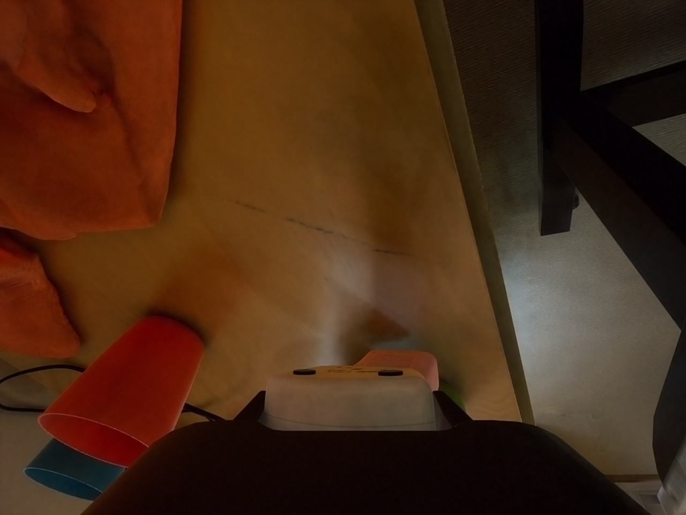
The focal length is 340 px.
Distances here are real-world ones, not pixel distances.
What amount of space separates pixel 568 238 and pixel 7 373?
48.66 inches

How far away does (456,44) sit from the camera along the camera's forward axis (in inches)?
29.77

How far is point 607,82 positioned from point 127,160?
0.98m

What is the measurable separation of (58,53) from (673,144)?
45.17 inches

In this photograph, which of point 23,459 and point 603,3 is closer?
point 23,459

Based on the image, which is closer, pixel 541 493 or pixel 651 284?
pixel 541 493

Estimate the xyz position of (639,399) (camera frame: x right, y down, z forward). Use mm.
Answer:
(1240, 595, 1418)

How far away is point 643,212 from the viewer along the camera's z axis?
39.6 centimetres

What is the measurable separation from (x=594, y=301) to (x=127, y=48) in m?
1.39

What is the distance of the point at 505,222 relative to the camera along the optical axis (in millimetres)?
1008

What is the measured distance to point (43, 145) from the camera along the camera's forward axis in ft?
0.49

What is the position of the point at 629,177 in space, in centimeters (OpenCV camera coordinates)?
(36.1, -10.0, 42.7)

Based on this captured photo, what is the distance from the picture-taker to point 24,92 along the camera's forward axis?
141 millimetres

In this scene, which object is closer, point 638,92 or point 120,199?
point 120,199

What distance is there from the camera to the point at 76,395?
202 mm

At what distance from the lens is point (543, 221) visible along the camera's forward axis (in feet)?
2.84

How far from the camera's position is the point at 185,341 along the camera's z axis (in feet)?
0.84
